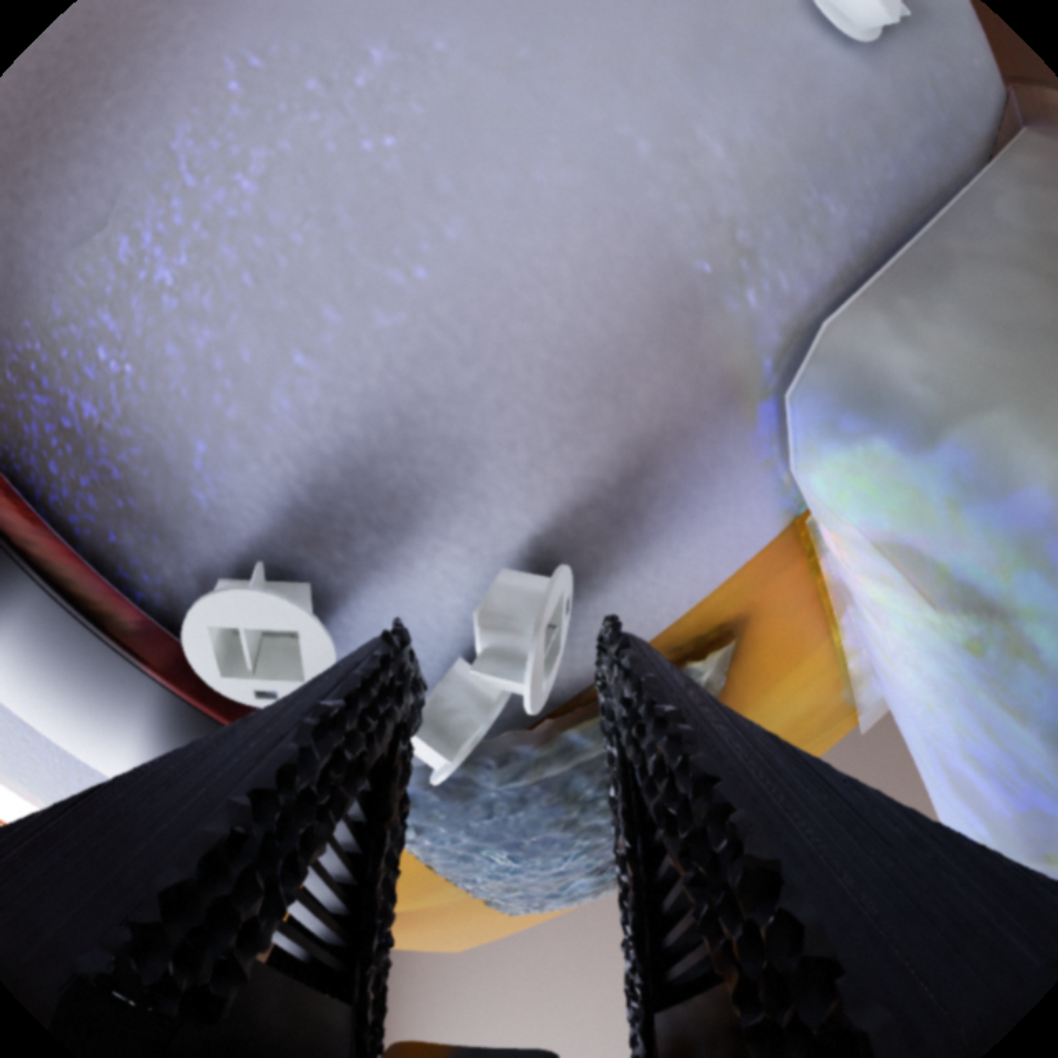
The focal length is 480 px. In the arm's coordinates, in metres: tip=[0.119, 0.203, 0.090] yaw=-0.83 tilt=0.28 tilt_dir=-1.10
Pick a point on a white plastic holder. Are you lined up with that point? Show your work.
White plastic holder: pixel (532, 628)
Spot straight below the gripper: (500, 625)
Error right in the image ≈ 0.006 m
Error up in the image ≈ 0.002 m
Image right, in the arm's axes = (cos(yaw), sin(yaw)) = (cos(-0.83), sin(-0.83)) = (0.675, -0.738)
Image up, in the arm's axes = (-sin(yaw), cos(yaw)) = (0.738, 0.675)
Move = error right × image right + error up × image up = 0.006 × (0.675, -0.738) + 0.002 × (0.738, 0.675) = (0.006, -0.003) m
Goal = tip + move = (0.119, 0.203) + (0.006, -0.003) = (0.125, 0.200) m
Length of the move = √(0.006² + (-0.003)²) = 0.007 m
Lined up (within 0.02 m)? 0.007 < 0.02, so yes
